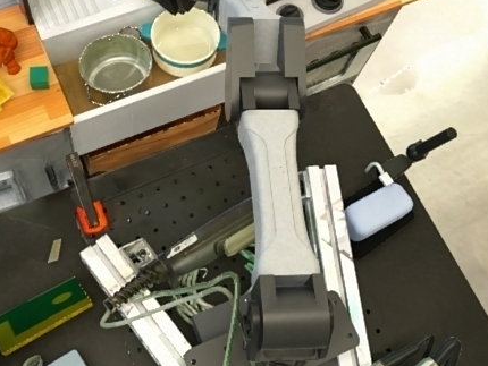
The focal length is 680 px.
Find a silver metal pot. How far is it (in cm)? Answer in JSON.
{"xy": [122, 56], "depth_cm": 126.9}
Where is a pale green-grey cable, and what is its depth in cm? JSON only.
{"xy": [167, 306], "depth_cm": 72.2}
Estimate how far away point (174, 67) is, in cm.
121.7
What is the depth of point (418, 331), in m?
0.86
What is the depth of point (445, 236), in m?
1.68
